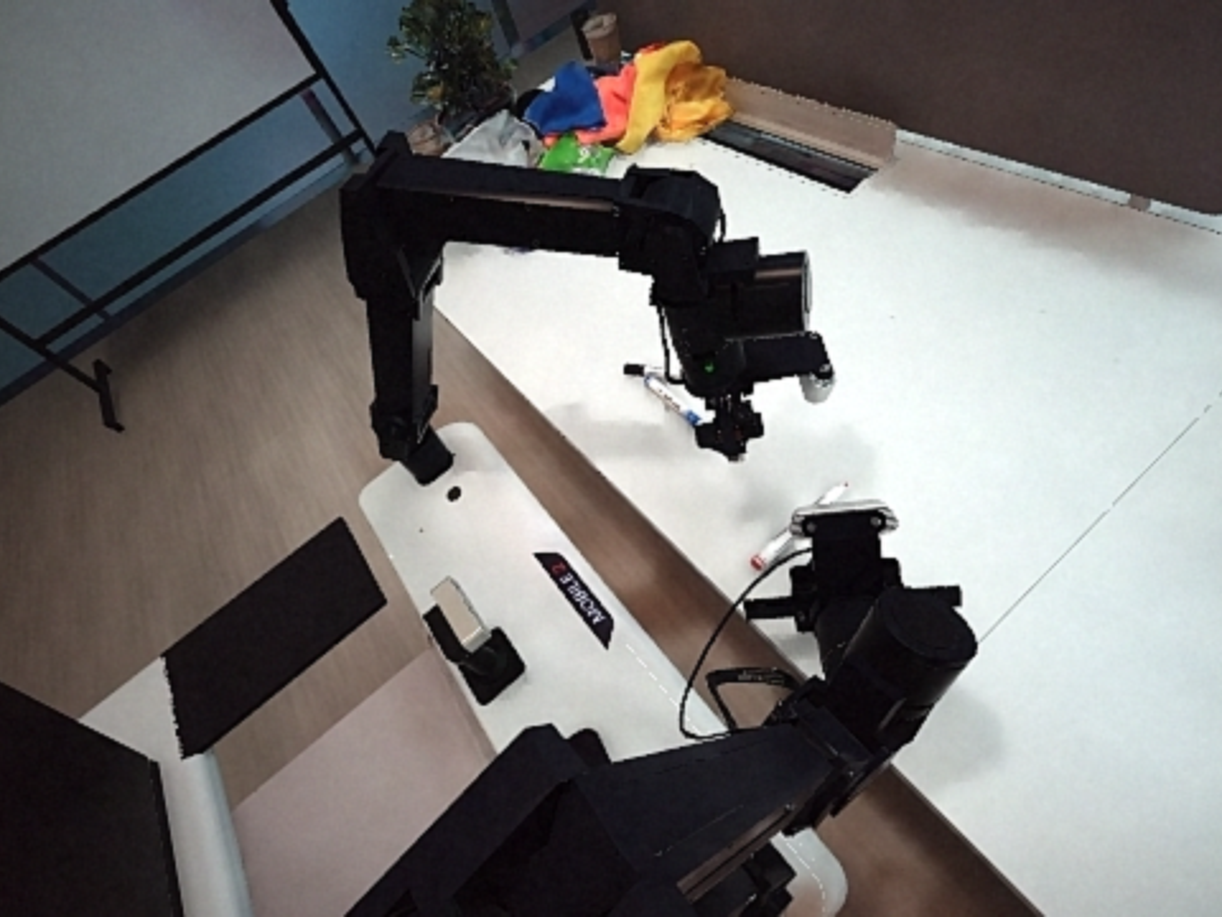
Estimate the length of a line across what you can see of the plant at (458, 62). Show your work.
Real size ≈ 16.5 cm
Opposite edges: (412, 87), (493, 44)
Size in the image = sqrt((493 - 412)^2 + (87 - 44)^2) = 92 px
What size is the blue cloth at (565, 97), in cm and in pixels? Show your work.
Real size ≈ 12.1 cm
Opposite edges: (532, 102), (598, 93)
Size in the image = sqrt((598 - 532)^2 + (102 - 93)^2) = 67 px
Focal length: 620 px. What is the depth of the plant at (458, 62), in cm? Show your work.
Distance = focal length * real size / size in the image = 620 * 16.5 / 92 = 111.2 cm
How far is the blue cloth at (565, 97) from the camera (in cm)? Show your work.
Distance = focal length * real size / size in the image = 620 * 12.1 / 67 = 112.0 cm
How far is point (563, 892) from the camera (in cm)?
20.2
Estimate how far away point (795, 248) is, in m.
0.877
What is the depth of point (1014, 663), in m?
0.521
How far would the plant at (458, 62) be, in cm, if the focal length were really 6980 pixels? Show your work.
Distance = focal length * real size / size in the image = 6980 * 16.5 / 92 = 1251.8 cm
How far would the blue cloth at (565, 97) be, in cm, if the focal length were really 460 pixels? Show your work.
Distance = focal length * real size / size in the image = 460 * 12.1 / 67 = 83.1 cm
